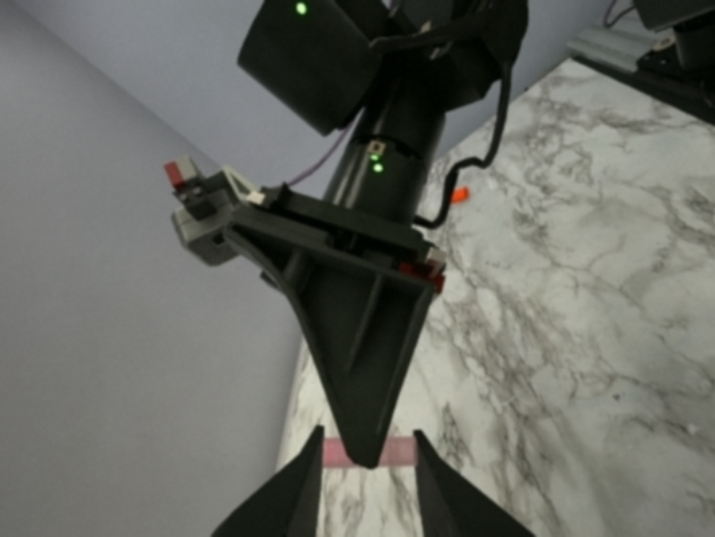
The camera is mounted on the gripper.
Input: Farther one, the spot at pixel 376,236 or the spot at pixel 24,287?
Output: spot at pixel 24,287
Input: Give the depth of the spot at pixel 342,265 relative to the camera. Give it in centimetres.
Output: 13.8
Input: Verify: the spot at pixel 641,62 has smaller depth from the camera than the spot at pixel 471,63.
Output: no
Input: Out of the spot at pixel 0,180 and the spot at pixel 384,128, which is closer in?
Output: spot at pixel 384,128
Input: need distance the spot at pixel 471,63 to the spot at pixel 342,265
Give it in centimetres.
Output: 13.7
